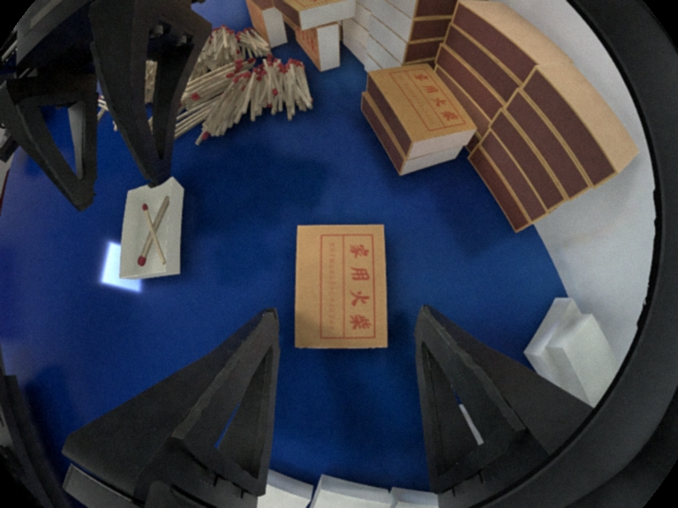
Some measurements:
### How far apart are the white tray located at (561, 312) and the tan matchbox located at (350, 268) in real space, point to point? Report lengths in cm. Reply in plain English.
The vector from the white tray located at (561, 312) to the tan matchbox located at (350, 268) has a length of 11.1 cm.

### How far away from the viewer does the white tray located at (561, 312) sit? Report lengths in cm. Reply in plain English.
The white tray located at (561, 312) is at a depth of 10.4 cm.

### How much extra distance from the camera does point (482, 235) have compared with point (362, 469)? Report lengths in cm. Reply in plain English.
Point (482, 235) sits deeper in the scene than point (362, 469), by 2.5 cm.

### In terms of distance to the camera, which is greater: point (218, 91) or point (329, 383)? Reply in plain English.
From the camera's viewpoint, the farther of point (218, 91) and point (329, 383) is point (218, 91).

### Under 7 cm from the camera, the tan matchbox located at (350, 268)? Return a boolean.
False

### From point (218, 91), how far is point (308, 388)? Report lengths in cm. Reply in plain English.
The 3D distance between point (218, 91) and point (308, 388) comes to 18.6 cm.

